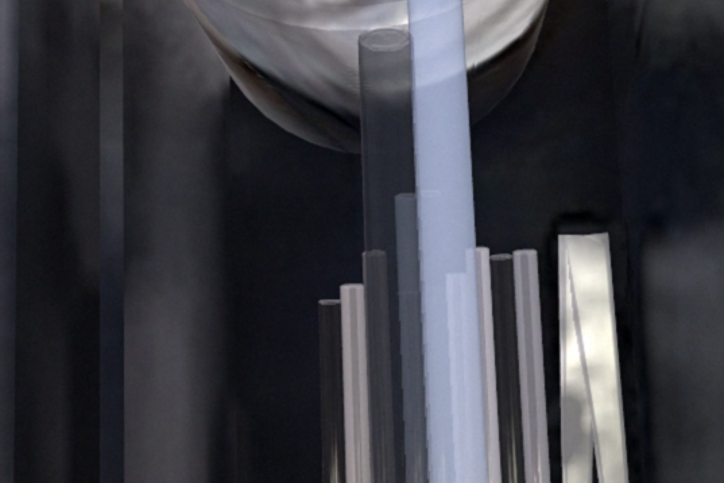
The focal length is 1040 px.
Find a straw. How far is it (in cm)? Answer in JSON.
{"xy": [444, 96], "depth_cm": 11.2}
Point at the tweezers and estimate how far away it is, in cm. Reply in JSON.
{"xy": [593, 297], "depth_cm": 26.4}
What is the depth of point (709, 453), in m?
0.20
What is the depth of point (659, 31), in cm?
22.3
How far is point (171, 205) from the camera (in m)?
0.21
